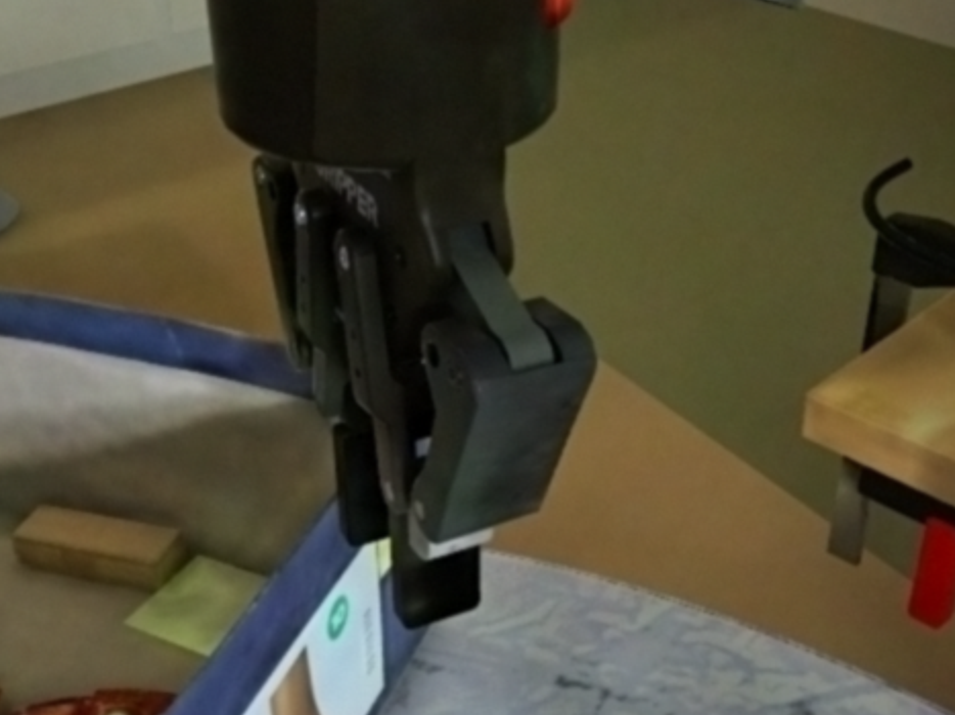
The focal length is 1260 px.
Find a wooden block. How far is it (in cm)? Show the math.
Position in the image: (37, 534)
Edges: (14, 531), (182, 563)
Apparent size = √((182 − 14)² + (563 − 531)²) = 171 px
Actual size ≈ 7.9 cm
Depth = focal length × actual size / apparent size = 1260 × 7.9 / 171 = 58.2 cm
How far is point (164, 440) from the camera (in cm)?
56.5
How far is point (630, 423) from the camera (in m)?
1.940
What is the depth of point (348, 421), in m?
0.328
